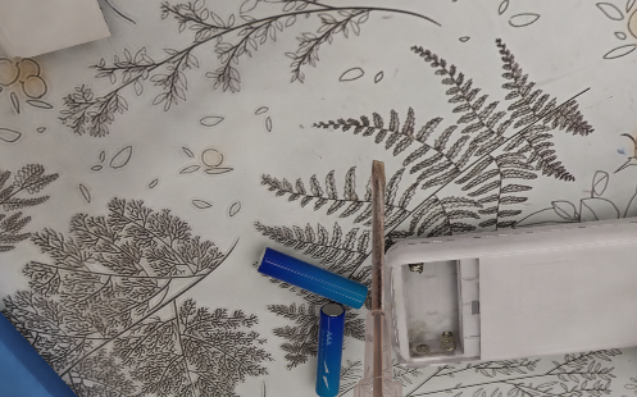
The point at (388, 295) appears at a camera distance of 28.4 cm.
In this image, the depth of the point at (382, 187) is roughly 17.8 cm.
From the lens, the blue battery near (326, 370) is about 30.2 cm away.
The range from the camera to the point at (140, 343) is 31.2 cm.
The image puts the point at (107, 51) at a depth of 25.8 cm.
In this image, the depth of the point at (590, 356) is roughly 30.7 cm.
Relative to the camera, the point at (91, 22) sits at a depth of 24.9 cm.
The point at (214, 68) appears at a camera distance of 25.8 cm.
